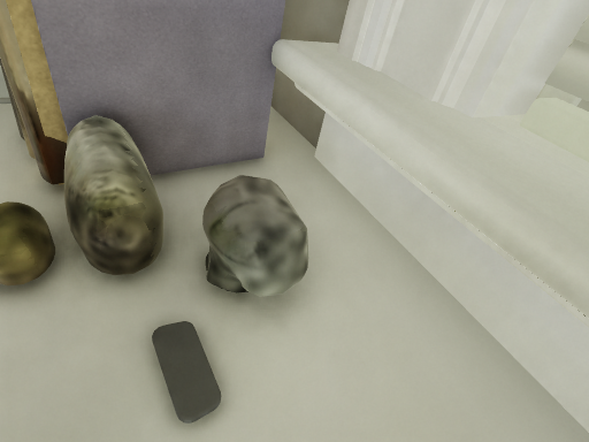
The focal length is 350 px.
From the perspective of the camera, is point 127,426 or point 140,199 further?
point 140,199

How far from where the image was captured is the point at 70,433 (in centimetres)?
12.0

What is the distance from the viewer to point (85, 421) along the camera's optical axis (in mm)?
123

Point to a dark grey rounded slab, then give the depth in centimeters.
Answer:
(196, 401), 13.2 centimeters

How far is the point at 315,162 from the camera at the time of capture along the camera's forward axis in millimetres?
297

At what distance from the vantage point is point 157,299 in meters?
0.166

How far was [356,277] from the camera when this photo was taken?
201mm

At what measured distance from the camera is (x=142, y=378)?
0.452 feet

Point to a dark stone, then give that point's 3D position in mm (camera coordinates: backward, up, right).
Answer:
(244,261), at (-146, -17, -21)

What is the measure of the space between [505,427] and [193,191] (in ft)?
0.684

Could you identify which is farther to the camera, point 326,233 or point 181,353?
point 326,233

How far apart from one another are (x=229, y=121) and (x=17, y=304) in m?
0.161

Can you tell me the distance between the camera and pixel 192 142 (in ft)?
0.795

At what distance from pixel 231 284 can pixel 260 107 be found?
0.140 meters

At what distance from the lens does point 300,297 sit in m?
0.183

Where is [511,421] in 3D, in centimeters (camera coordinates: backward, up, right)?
(-15.2, -8.6, 9.3)

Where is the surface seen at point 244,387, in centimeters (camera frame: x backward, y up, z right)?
(-14.2, -6.7, -2.0)

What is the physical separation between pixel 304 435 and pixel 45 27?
0.211 metres

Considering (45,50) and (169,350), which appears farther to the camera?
(45,50)
